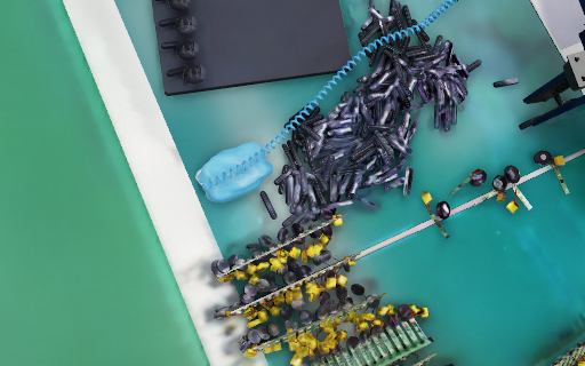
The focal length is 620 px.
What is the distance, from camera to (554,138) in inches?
24.35

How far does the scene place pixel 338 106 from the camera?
1.932ft

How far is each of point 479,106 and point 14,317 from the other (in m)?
0.47

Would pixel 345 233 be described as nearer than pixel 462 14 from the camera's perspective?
Yes

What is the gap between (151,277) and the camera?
0.55m

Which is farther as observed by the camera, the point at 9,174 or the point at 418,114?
the point at 418,114

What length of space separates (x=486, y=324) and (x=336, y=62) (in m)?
0.28

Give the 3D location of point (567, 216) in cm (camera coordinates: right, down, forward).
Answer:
(26.6, 3.3, 59.9)

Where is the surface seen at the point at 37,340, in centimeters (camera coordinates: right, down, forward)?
(-21.9, 13.5, 53.1)

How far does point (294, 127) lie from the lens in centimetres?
57.6

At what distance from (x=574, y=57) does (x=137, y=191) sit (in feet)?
1.27

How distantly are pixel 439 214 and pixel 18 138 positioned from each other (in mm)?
397

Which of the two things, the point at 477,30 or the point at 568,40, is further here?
the point at 568,40

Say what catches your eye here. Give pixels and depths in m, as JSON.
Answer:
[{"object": "finished earbud", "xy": [187, 26], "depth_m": 0.585}]

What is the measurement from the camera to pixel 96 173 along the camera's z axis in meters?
0.57

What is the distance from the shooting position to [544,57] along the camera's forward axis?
0.64 m

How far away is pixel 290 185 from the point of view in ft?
1.86

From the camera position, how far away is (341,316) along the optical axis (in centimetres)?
53.5
